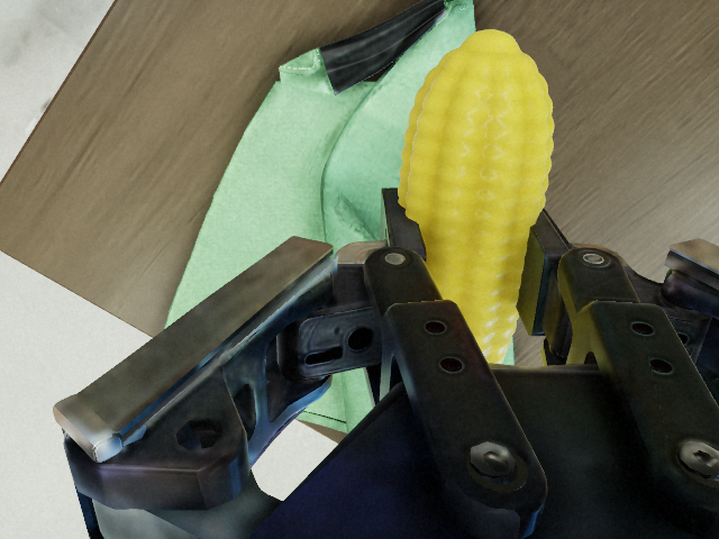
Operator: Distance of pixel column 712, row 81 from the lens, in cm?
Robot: Roughly 27 cm.
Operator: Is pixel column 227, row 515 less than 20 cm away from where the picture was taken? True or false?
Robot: True.
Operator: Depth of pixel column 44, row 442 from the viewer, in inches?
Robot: Roughly 51 in.
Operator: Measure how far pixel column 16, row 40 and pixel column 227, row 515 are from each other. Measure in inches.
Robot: Roughly 40 in.
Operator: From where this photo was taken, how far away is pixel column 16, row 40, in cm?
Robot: Roughly 90 cm.
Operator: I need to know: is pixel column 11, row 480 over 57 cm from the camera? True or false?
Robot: True.
